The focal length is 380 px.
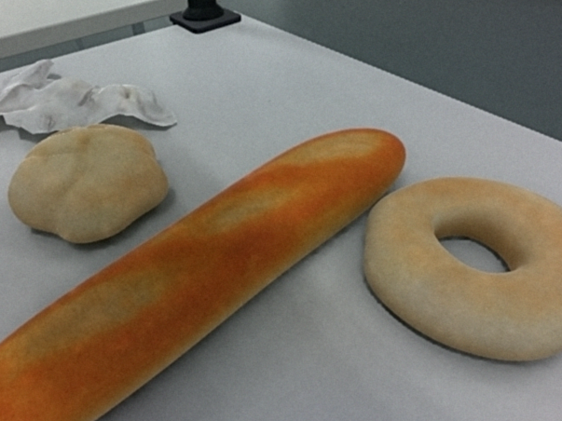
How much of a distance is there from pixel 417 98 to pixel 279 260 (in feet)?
0.788

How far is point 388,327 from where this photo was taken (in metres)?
0.187

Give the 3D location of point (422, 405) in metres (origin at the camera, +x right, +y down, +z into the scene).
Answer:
(0.057, 0.081, 0.160)

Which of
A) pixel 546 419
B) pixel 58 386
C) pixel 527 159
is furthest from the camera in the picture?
pixel 527 159

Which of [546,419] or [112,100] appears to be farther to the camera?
[112,100]

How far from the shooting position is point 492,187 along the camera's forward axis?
0.222m

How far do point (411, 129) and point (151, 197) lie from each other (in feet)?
0.690

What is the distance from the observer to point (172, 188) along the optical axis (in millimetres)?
260

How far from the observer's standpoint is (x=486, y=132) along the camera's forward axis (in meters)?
0.317

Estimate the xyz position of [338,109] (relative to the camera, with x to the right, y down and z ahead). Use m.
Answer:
(0.046, -0.086, 0.344)

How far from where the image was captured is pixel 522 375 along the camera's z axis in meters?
0.173

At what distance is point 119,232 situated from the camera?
226mm

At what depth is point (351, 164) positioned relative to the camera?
8.75 inches

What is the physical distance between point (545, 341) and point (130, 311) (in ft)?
0.544

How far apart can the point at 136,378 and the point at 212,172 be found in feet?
0.535

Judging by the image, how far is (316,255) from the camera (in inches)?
8.60

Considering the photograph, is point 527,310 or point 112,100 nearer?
point 527,310
